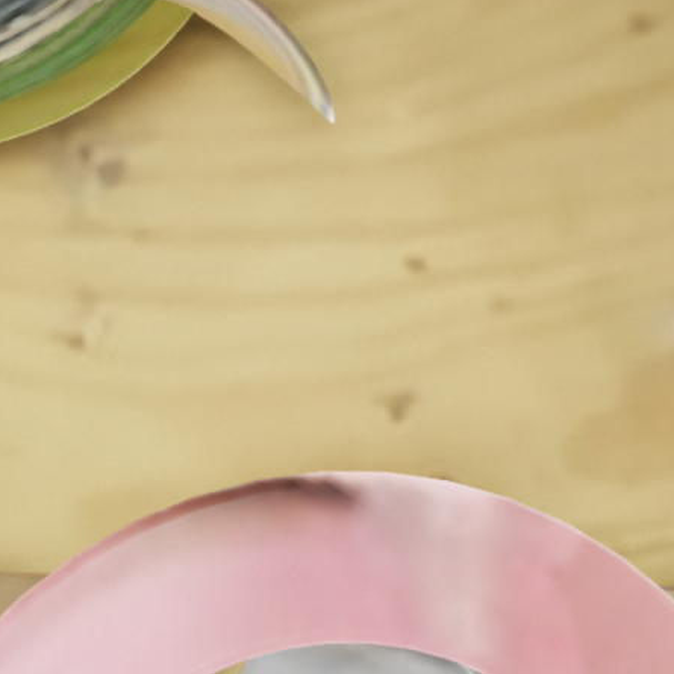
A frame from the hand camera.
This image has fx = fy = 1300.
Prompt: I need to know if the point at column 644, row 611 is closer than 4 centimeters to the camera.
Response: no

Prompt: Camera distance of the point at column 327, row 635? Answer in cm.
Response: 8.9 centimeters

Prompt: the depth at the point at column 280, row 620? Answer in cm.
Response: 8.8 centimeters

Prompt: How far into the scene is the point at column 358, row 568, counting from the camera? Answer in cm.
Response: 8.9 centimeters

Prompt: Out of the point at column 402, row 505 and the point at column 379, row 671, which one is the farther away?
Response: the point at column 379, row 671

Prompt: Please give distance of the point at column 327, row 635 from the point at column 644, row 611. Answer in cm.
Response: 2.2 centimeters

